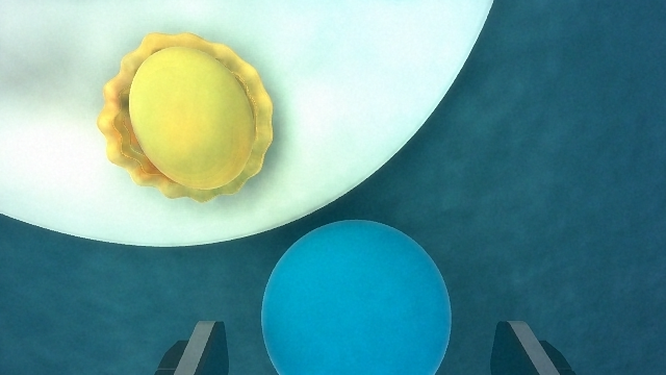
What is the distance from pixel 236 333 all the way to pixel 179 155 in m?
0.104

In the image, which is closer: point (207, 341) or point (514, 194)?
point (207, 341)

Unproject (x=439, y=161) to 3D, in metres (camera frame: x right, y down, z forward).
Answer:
(0.040, -0.010, 0.157)

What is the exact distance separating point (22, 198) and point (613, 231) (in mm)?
225

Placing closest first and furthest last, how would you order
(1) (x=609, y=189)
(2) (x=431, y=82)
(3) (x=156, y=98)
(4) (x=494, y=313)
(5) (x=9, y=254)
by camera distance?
(3) (x=156, y=98) → (2) (x=431, y=82) → (5) (x=9, y=254) → (1) (x=609, y=189) → (4) (x=494, y=313)

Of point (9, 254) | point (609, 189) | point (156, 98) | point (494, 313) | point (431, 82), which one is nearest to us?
point (156, 98)

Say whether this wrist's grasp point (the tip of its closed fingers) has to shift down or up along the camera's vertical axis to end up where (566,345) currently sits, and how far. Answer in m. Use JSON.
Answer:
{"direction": "down", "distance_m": 0.033}

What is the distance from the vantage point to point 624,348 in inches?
8.49

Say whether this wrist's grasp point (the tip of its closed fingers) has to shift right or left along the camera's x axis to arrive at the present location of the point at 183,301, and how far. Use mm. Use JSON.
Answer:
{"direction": "left", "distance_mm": 69}

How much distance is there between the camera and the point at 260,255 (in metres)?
0.163

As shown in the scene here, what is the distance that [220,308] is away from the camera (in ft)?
0.562

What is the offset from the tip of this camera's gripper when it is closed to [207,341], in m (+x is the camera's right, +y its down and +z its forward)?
(-0.043, -0.004, -0.019)

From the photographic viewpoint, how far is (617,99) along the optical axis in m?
0.156

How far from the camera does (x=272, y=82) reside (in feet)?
0.440

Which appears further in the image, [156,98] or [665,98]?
[665,98]

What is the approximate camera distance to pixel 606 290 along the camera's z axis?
196 mm

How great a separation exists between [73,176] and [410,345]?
11.3cm

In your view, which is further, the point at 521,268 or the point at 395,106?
the point at 521,268

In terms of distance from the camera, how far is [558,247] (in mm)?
182

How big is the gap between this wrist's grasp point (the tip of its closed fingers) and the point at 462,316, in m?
0.079

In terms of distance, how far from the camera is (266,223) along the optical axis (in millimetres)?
138

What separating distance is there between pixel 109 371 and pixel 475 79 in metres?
0.188

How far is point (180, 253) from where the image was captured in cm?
15.8

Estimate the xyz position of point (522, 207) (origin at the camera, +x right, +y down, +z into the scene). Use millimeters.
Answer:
(78, 8, 170)

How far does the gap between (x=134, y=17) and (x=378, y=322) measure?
0.364 feet

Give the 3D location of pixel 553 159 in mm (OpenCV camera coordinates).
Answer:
(86, -11, 163)

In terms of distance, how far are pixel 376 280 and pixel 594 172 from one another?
0.368 ft
